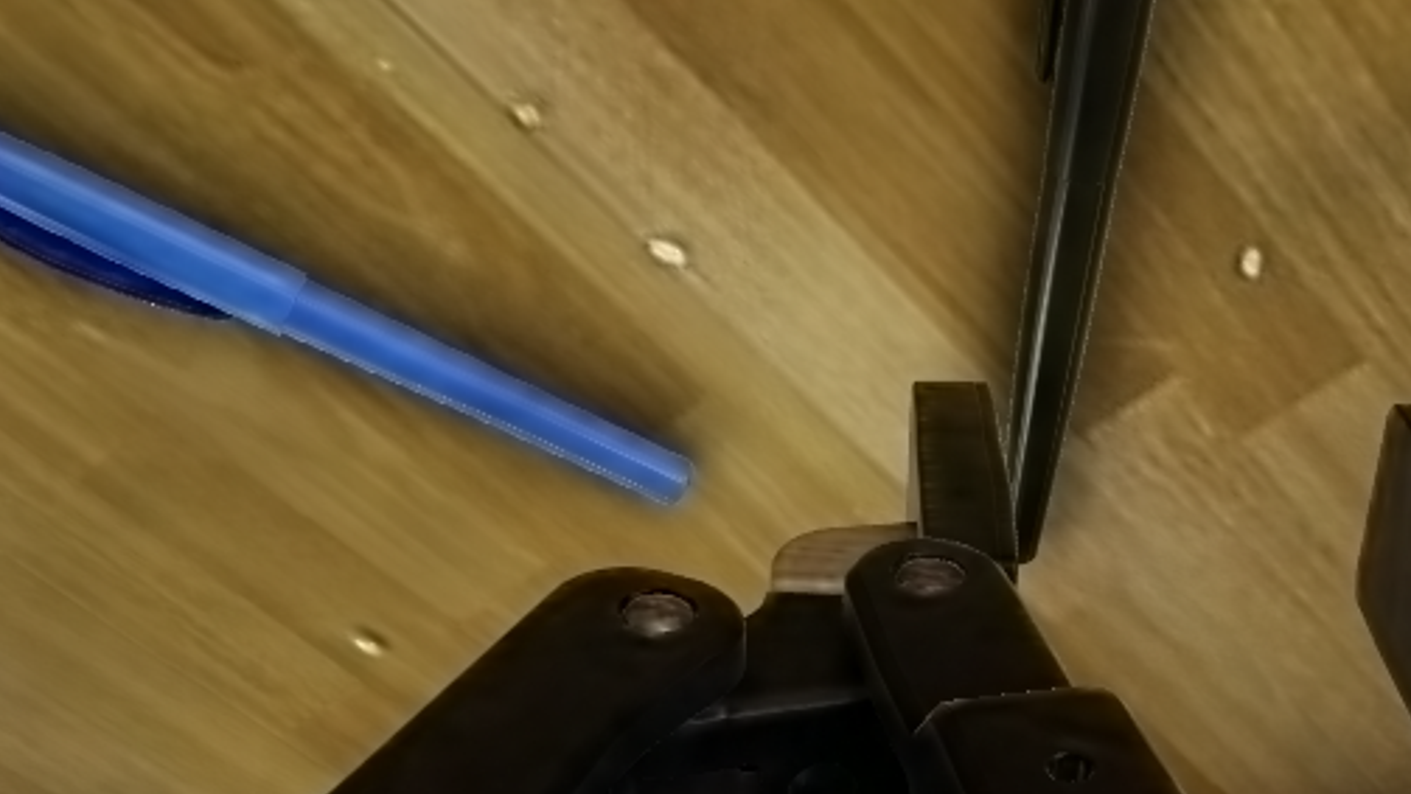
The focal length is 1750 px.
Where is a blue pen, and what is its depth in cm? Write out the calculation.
Location: (323, 318)
Edge pixels: (294, 305), (686, 486)
Apparent size = √((686 - 294)² + (486 - 305)²) = 432 px
Actual size ≈ 7.3 cm
Distance = focal length × actual size / apparent size = 1750 × 7.3 / 432 = 29.6 cm
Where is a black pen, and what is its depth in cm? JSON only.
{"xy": [1056, 360], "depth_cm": 29.2}
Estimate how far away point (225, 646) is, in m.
0.35
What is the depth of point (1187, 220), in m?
0.29
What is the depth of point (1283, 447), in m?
0.32
